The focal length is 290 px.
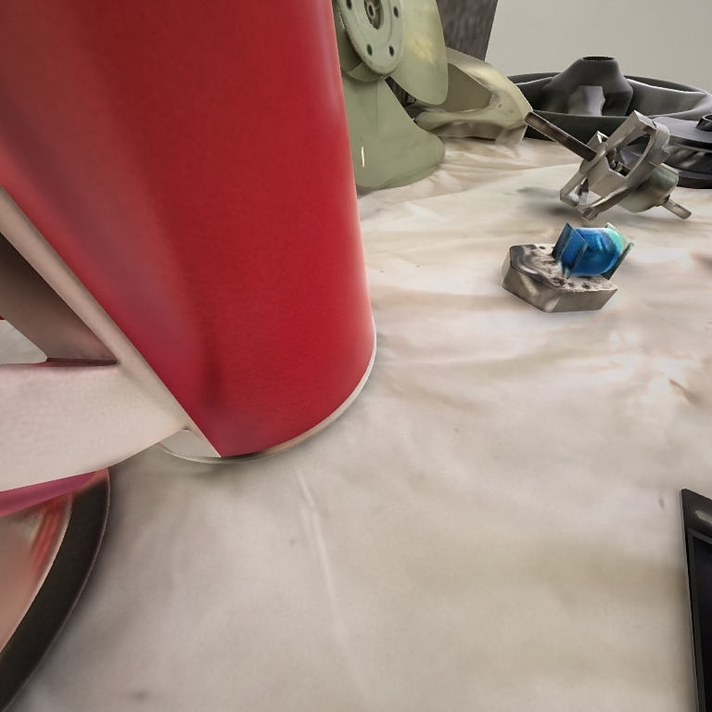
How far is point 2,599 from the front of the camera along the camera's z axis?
0.097 m

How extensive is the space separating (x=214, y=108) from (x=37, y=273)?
5.4 cm

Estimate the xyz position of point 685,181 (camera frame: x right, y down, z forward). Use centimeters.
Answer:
(38.3, -20.3, 33.2)

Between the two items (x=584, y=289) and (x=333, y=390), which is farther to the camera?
(x=584, y=289)

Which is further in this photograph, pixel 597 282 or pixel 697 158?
pixel 697 158

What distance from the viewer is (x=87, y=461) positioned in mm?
78

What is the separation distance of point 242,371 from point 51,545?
10.4 cm

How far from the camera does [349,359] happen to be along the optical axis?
5.88 inches

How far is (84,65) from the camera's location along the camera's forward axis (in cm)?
5.0

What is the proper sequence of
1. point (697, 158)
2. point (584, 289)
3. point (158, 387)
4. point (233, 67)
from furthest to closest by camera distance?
1. point (697, 158)
2. point (584, 289)
3. point (158, 387)
4. point (233, 67)

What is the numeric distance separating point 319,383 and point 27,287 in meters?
0.097

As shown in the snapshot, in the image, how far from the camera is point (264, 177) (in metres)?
0.076

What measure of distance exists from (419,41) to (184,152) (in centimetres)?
54.9

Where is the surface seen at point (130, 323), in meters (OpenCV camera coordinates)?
(-0.067, -0.010, 0.084)

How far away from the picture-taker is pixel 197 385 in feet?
0.350

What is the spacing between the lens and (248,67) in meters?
0.063

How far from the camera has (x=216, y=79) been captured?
0.060 metres
